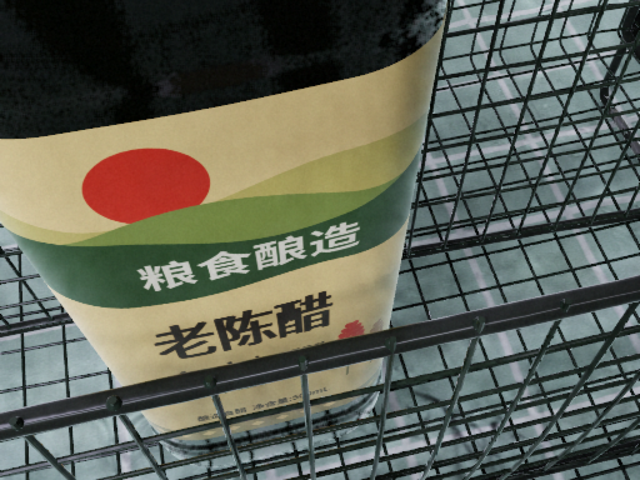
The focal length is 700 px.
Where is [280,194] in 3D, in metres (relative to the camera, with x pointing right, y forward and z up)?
(-0.005, 0.092, 0.006)

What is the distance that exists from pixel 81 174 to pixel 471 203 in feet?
0.771

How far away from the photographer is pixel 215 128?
0.078m

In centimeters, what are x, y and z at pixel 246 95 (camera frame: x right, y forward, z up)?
(-0.8, 7.5, 1.6)

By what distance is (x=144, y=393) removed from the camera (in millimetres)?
95

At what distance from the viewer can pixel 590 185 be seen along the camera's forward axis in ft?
0.979

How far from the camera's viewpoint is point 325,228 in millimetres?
103

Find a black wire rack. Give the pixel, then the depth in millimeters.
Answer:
(610,293), 103 millimeters

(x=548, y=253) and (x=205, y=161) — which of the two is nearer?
(x=205, y=161)

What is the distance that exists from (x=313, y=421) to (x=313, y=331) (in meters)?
0.057

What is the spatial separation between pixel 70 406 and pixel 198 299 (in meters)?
0.025

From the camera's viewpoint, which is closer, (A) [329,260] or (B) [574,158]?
(A) [329,260]

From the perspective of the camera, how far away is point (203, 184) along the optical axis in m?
0.086

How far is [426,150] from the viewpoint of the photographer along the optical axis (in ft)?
0.608

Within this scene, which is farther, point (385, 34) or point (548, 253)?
point (548, 253)

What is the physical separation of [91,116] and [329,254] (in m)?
0.047

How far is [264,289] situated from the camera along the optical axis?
11.3 centimetres

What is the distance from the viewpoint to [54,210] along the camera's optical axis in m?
0.085
